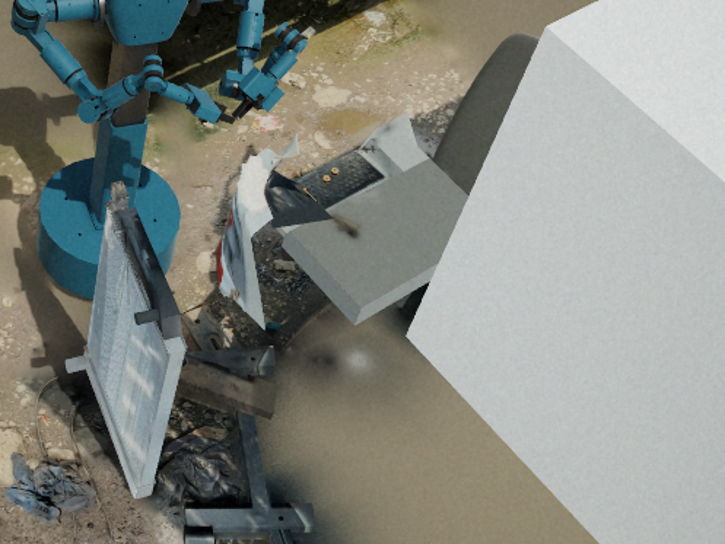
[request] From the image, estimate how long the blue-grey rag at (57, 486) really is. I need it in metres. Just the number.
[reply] 0.29
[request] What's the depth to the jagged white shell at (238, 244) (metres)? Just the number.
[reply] 4.46
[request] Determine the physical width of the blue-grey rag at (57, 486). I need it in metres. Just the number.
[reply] 0.17
